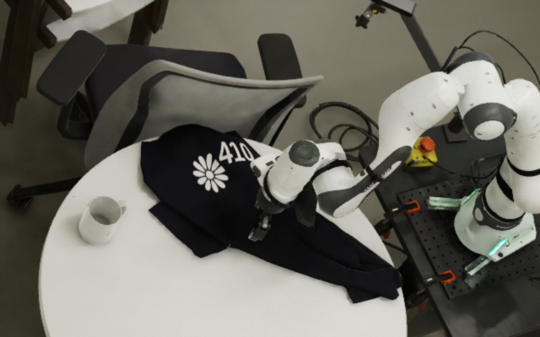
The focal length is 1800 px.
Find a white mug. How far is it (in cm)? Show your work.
Location: (96, 219)
Edges: (89, 242), (111, 198)
Size in the image = √((111 - 89)² + (242 - 198)²) = 49 px
Real size ≈ 12.0 cm
Distance = focal length · real size / size in the image = 1800 · 12.0 / 49 = 440.8 cm
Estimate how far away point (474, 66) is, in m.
4.044
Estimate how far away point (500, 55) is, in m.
5.958
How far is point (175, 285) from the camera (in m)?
4.273
